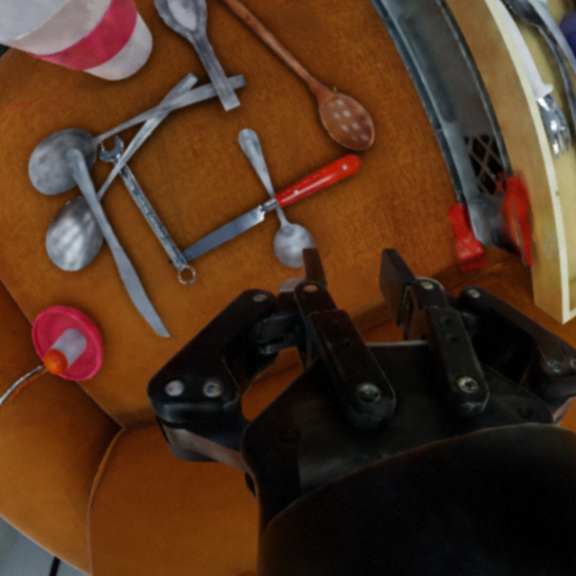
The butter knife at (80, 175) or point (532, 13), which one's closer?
The closer one is point (532, 13).

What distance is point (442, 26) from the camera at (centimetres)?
Approximately 21.6 centimeters.

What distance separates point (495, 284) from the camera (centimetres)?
34.7 centimeters, roughly.

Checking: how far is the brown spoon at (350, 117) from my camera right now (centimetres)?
Maybe 30.0 centimeters.

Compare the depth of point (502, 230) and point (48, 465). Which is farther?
It would be point (48, 465).

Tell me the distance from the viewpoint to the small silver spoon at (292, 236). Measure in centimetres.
33.1 centimeters or so.

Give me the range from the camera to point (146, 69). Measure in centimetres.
It's 27.4 centimeters away.

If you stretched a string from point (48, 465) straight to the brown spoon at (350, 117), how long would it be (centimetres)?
52.6 centimeters or so.

